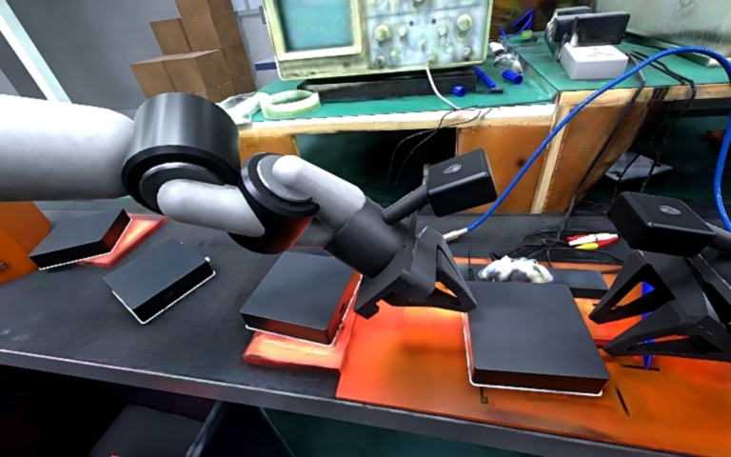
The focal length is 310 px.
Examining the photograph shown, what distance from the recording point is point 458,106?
0.435 meters

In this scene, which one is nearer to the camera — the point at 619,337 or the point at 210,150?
the point at 210,150

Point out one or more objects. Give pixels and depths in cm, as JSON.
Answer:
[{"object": "orange-red slab", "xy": [144, 222], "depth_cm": 58.6}, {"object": "power strip", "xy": [591, 59], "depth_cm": 39.6}, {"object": "orange rectangular block", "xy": [290, 356], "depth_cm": 32.4}, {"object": "blue cable", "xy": [728, 68], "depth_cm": 33.6}]

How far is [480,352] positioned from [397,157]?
552 millimetres

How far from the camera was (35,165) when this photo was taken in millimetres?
158

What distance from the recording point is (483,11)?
0.415m

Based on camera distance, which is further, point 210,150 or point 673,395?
point 673,395

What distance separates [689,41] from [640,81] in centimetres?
15.4

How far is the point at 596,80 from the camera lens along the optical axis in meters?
0.407

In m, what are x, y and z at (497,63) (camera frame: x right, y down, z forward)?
(0.248, -0.310, 0.588)

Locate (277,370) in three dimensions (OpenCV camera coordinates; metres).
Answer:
(-0.092, 0.149, 0.329)

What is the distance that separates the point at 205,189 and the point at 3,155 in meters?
0.089

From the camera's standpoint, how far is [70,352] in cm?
37.7

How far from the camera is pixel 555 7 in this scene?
2.443 ft

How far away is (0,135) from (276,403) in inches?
11.73

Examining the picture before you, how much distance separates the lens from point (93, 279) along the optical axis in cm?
48.4

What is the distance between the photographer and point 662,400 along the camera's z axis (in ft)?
0.864

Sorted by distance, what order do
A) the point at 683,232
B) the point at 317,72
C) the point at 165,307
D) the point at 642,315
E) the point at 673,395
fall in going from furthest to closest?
the point at 317,72, the point at 165,307, the point at 642,315, the point at 673,395, the point at 683,232
